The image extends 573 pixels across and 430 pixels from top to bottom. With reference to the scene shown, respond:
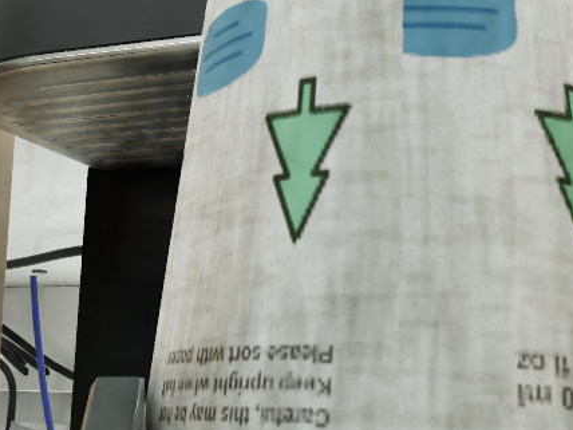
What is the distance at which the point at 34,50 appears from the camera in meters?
0.318

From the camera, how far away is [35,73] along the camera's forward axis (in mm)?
324

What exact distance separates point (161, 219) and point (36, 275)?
2.143 feet

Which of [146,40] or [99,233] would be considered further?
[99,233]

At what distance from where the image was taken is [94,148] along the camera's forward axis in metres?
0.407

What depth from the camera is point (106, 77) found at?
1.064 feet

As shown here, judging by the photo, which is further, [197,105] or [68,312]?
[68,312]

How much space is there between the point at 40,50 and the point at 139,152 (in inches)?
3.88

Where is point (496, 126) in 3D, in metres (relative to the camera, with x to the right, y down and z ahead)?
(0.024, -0.010, 0.136)

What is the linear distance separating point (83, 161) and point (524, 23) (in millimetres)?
308

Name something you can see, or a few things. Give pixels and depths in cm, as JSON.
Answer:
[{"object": "drip tray", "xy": [86, 121], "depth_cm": 37.2}]

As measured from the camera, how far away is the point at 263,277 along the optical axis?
136mm

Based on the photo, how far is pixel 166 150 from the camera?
1.338ft

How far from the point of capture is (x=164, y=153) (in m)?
0.412

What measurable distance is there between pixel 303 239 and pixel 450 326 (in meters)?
0.020

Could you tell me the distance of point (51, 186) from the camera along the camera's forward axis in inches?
26.33

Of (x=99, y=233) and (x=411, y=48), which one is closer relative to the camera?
(x=411, y=48)

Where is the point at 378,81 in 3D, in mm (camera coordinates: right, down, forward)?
(11, -16, 138)
